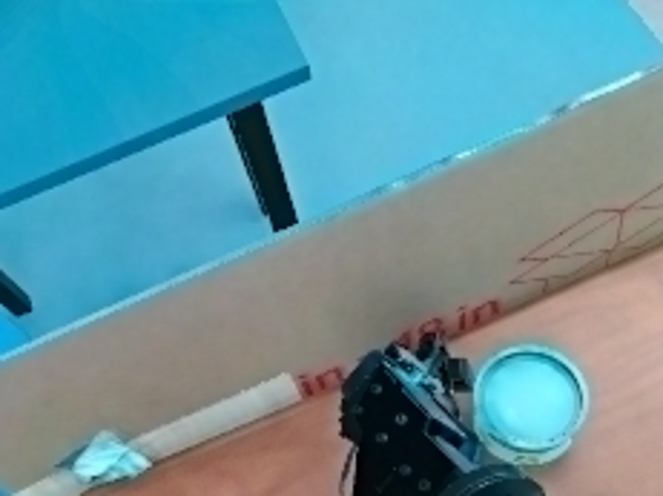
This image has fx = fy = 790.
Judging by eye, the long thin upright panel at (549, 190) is 20 in from the camera.
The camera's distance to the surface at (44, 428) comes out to 19 in.
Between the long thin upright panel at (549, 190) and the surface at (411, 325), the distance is 5 in.
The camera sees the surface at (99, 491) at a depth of 21 in.
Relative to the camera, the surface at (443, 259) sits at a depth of 20 in.
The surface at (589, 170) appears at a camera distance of 20 in.
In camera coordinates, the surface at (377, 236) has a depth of 18 in.
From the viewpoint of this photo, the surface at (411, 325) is 22 in away.
